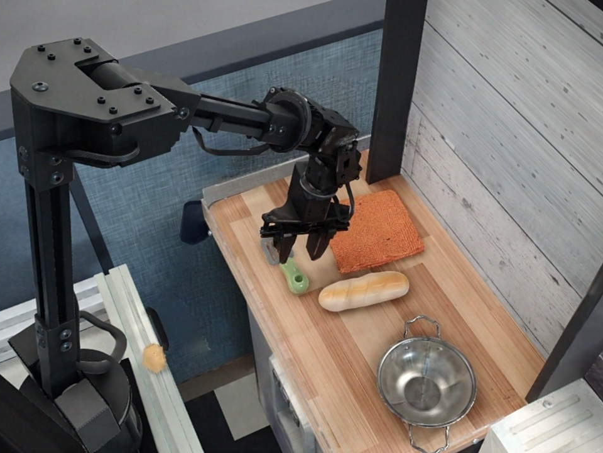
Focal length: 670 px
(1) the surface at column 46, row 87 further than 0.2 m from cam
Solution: Yes.
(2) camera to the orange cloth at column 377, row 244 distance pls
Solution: The orange cloth at column 377, row 244 sits about 0.787 m away.
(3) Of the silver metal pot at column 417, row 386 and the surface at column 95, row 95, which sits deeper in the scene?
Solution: The silver metal pot at column 417, row 386 is further away.
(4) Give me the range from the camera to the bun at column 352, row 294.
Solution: Roughly 0.725 m.
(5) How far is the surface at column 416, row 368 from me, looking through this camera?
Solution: Depth: 0.691 m.
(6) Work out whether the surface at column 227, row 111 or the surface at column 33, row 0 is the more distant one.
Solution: The surface at column 33, row 0 is farther.
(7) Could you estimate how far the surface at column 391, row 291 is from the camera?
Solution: That's 0.733 m.
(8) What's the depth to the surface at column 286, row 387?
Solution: It's 0.815 m away.
